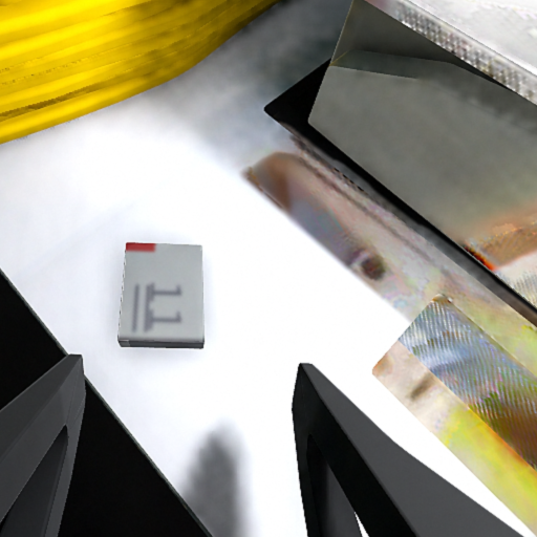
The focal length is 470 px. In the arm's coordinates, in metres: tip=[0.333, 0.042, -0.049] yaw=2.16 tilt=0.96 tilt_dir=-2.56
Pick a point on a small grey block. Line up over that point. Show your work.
Small grey block: pixel (149, 296)
Going straight down, the gripper lands at: (187, 403)
Error right in the picture: about -0.014 m
Error up in the picture: about 0.030 m
Picture right, in the arm's axes = (cos(yaw), sin(yaw)) = (cos(2.16), sin(2.16)) = (-0.556, 0.831)
Picture up, in the arm's axes = (-sin(yaw), cos(yaw)) = (-0.831, -0.556)
Move = error right * picture right + error up * picture up = -0.014 * (-0.556, 0.831) + 0.030 * (-0.831, -0.556) = (-0.017, -0.028) m
Target = tip + move = (0.333, 0.042) + (-0.017, -0.028) = (0.316, 0.014) m
Length of the move = sqrt((-0.017)^2 + (-0.028)^2) = 0.033 m
Lined up before moving (within 0.02 m)? 0.033 >= 0.02, so no
